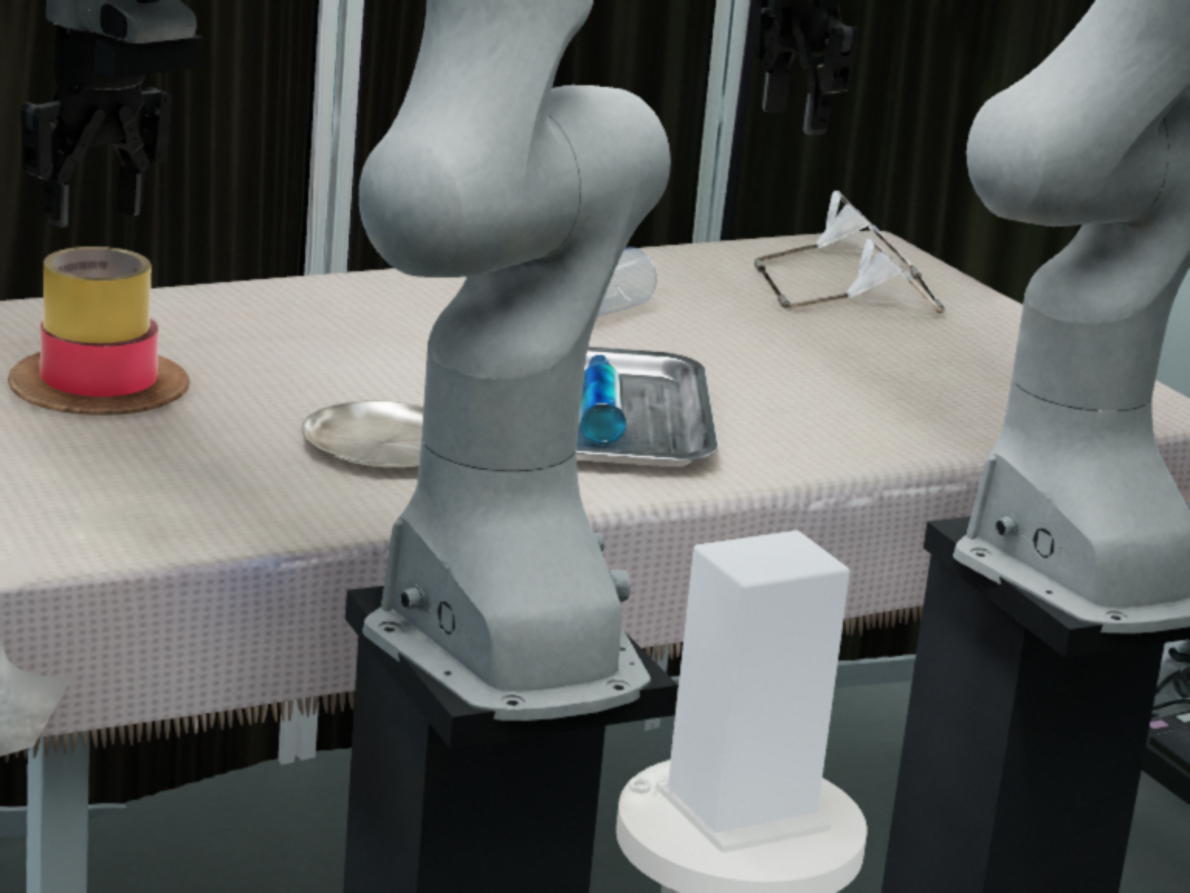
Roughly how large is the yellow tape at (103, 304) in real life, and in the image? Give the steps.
True size ≈ 9.1 cm
Edge pixels: (43, 294), (150, 294)
Size in the image = 150 − 43 = 107 px
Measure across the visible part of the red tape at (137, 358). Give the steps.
True size ≈ 10.0 cm
Edge pixels: (40, 359), (157, 356)
Size in the image = √((157 − 40)² + (359 − 356)²) = 117 px
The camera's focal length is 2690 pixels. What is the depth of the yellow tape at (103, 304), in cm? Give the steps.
Distance = focal length × true size ÷ size in the image = 2690 × 9.1 ÷ 107 = 228.8 cm
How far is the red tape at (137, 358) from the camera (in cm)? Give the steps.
Distance = focal length × true size ÷ size in the image = 2690 × 10.0 ÷ 117 = 229.9 cm
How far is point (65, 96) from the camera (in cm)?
219.6
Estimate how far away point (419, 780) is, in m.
1.913
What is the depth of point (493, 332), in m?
1.838
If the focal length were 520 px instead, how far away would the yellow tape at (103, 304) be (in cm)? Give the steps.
Distance = focal length × true size ÷ size in the image = 520 × 9.1 ÷ 107 = 44.2 cm
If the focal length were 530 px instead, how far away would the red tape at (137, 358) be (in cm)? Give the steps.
Distance = focal length × true size ÷ size in the image = 530 × 10.0 ÷ 117 = 45.3 cm
